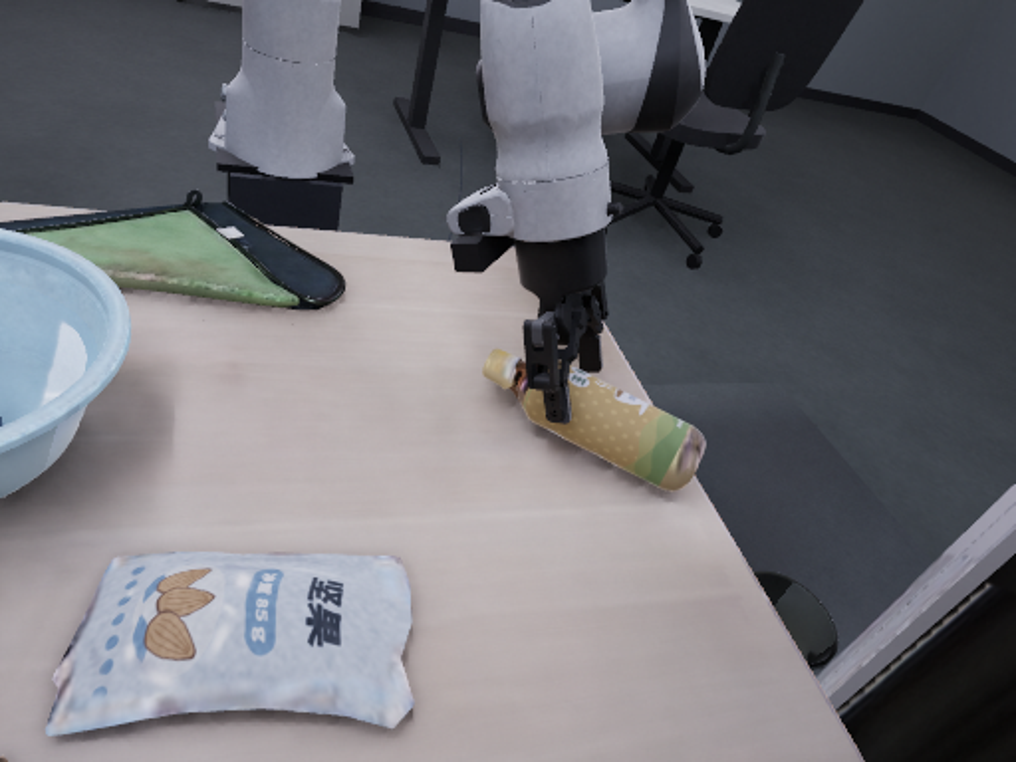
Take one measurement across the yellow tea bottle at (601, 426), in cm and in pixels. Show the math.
Actual size ≈ 6.2 cm
Opposite edges: (589, 451), (620, 389)
Apparent size = √((620 - 589)² + (451 - 389)²) = 69 px
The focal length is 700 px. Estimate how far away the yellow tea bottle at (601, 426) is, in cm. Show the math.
Depth = focal length · actual size / apparent size = 700 · 6.2 / 69 = 62.9 cm
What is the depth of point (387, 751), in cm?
41.0
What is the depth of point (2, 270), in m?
0.540
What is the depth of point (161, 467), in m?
0.522
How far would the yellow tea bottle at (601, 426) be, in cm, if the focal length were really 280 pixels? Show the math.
Depth = focal length · actual size / apparent size = 280 · 6.2 / 69 = 25.2 cm
